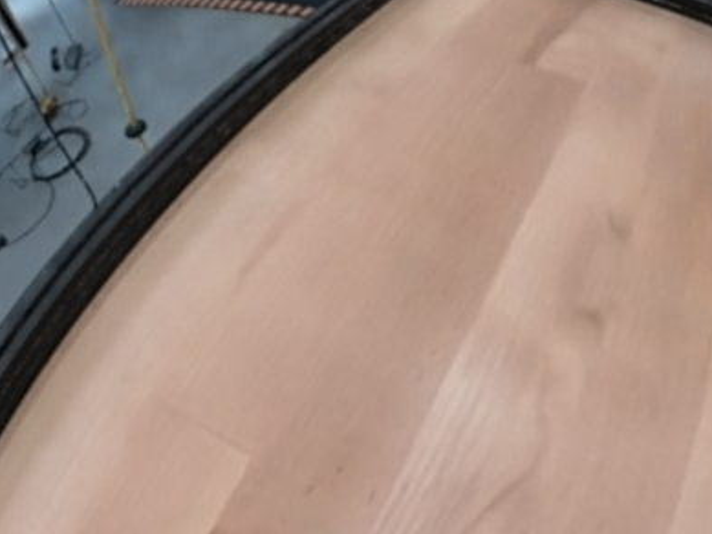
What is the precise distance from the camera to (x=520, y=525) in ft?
0.479

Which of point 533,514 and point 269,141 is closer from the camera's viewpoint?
point 533,514

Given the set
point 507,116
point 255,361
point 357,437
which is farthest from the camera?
point 507,116

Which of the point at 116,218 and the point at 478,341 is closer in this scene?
the point at 478,341

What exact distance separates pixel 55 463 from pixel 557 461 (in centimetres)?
19.3

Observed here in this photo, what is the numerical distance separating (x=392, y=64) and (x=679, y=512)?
0.278 meters

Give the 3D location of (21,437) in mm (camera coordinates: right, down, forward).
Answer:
(-148, 69, 188)

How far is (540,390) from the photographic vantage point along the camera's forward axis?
0.566 ft

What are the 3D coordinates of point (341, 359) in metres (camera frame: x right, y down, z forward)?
(-0.006, 0.034, 0.191)

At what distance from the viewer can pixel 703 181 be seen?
8.75 inches

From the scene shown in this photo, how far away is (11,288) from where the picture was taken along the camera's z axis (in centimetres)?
139.4

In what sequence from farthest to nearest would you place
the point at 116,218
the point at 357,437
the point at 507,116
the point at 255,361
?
the point at 507,116, the point at 116,218, the point at 255,361, the point at 357,437

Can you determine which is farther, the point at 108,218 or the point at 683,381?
the point at 108,218

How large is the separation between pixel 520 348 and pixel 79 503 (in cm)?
18.0

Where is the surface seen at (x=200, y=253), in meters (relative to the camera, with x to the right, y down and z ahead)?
(-0.071, -0.007, 0.231)

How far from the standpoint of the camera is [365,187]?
0.242m

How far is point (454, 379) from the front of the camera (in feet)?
0.590

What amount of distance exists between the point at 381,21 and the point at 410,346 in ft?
0.825

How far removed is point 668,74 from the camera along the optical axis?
0.280 meters

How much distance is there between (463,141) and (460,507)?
174 millimetres

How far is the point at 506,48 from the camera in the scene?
305 mm

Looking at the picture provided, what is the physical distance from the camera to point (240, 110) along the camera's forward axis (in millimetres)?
280

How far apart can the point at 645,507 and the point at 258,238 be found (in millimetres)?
189
